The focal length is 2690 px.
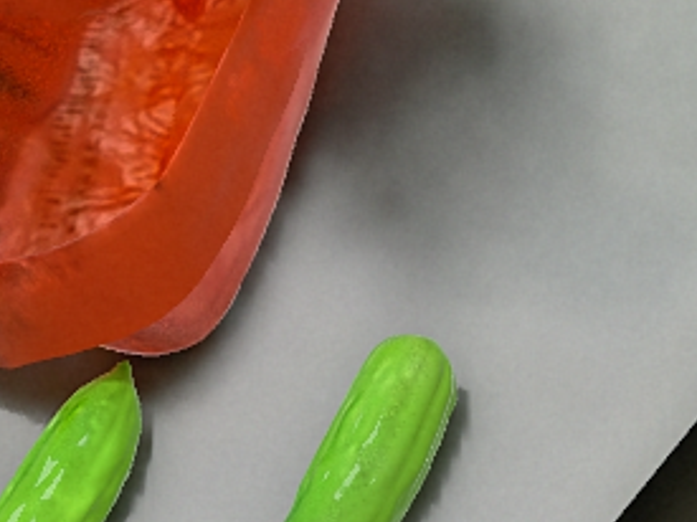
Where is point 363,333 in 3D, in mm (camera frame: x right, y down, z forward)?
(7, 32, 1205)

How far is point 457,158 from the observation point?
1236 millimetres

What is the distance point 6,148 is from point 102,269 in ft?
0.616

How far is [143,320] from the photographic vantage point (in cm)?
116.9

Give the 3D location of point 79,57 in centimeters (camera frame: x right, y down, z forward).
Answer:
(-13.3, -10.1, 133.6)

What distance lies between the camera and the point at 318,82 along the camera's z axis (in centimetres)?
128.6

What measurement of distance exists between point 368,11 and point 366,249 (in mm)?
134

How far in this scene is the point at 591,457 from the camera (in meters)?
1.135

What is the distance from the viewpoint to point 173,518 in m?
1.189

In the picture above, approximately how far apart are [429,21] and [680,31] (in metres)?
0.124

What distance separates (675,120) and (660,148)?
0.050 feet

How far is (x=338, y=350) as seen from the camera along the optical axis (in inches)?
47.43

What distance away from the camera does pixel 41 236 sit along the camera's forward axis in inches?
50.87

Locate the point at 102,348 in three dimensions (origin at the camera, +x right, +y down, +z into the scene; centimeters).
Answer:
(-11.4, 4.1, 124.9)

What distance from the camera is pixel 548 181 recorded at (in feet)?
3.981

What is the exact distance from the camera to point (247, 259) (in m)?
1.234
